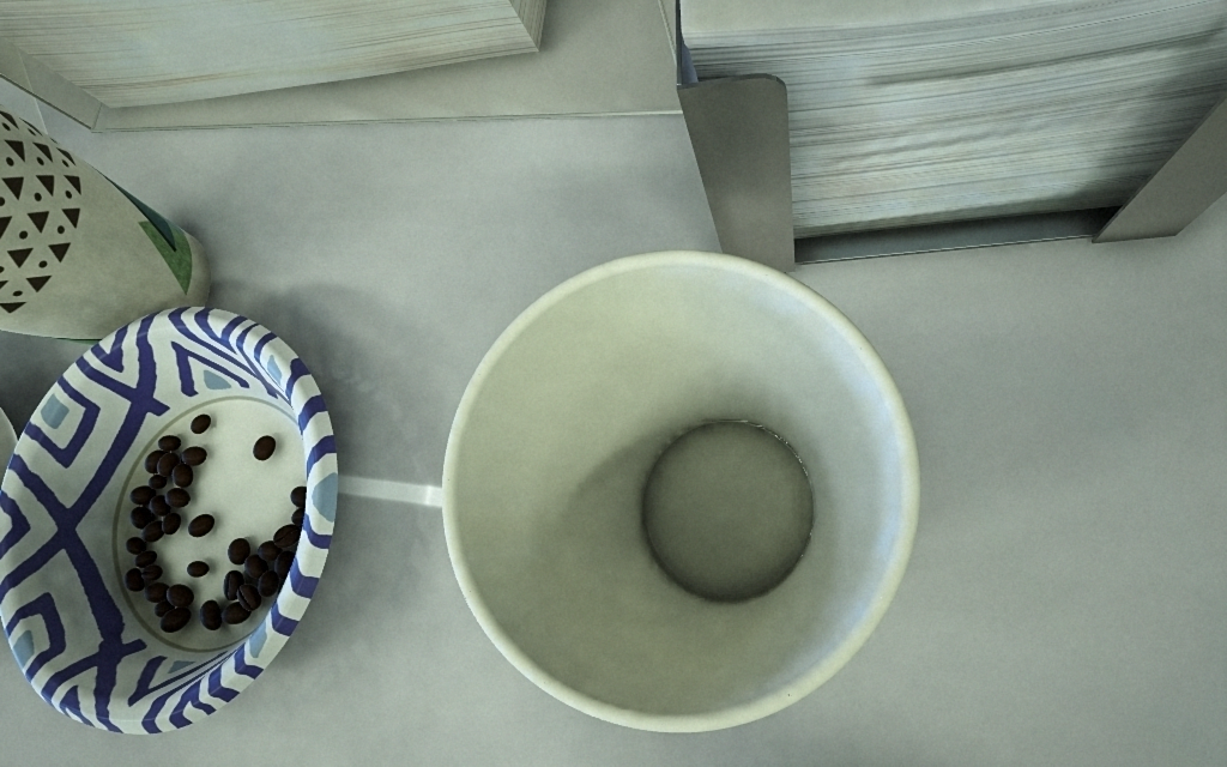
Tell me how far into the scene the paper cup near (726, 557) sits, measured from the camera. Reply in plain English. Its depth is about 22.8 centimetres.
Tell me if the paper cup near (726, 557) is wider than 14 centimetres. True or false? false
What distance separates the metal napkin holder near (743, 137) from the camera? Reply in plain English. Around 17.1 centimetres.
